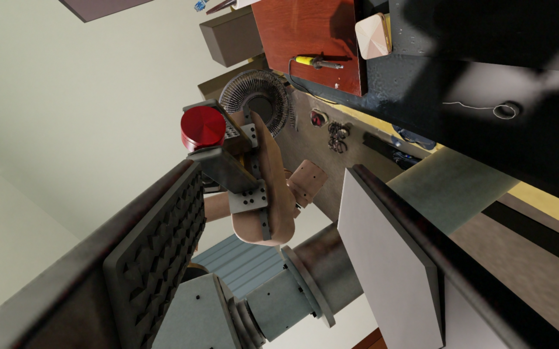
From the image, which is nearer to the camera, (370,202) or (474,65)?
(370,202)

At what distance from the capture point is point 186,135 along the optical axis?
0.541ft

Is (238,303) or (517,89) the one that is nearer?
(517,89)

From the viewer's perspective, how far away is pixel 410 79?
0.395 m

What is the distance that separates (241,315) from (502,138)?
0.505 meters

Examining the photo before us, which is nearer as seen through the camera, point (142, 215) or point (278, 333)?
point (142, 215)

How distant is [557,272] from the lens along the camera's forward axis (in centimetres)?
109.8

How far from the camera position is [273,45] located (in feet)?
2.325

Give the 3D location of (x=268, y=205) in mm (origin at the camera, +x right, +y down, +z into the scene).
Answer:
(-11, 29, 243)

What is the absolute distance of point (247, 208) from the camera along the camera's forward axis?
243mm

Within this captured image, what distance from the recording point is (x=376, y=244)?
60mm

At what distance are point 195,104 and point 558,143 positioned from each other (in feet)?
1.214

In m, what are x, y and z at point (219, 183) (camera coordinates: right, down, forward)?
(-0.051, 0.007, 0.216)

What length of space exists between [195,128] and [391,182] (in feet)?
1.815

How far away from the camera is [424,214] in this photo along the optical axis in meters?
0.530

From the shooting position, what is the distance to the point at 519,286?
1.302m

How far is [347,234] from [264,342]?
51.7cm
